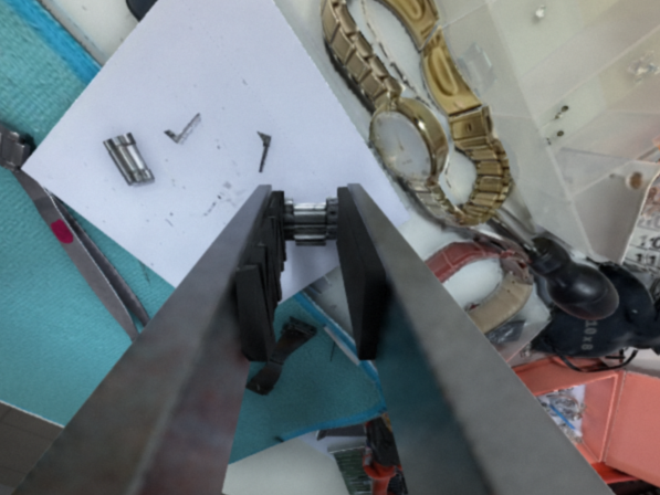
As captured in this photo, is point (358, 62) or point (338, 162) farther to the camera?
point (338, 162)

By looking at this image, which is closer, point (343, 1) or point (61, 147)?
point (343, 1)

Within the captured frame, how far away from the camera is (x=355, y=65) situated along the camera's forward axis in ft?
0.323

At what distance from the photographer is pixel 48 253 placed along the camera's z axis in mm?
134

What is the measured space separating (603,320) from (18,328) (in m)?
0.350

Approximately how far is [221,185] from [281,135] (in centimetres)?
3.3

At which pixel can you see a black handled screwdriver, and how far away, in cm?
(566, 276), 14.7 cm

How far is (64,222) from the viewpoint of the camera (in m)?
0.122

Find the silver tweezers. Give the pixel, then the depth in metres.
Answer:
[96,276], 0.132 metres

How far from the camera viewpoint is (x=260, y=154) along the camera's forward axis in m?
0.113

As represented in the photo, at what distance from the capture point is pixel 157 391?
2.3cm

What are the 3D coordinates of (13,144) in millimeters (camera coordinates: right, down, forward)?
(-124, -40, 106)

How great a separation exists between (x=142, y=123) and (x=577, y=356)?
0.284 metres

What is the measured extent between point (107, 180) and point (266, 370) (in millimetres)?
138

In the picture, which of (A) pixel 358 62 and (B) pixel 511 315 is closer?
(A) pixel 358 62

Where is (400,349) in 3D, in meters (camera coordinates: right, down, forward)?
(0.009, 0.013, 0.034)

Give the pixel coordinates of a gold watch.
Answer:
(402, 141)

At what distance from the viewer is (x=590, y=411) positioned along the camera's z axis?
0.729ft

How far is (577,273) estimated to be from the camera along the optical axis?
0.146 meters

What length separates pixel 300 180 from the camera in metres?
0.119

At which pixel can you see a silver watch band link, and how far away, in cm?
(301, 217), 8.2 cm
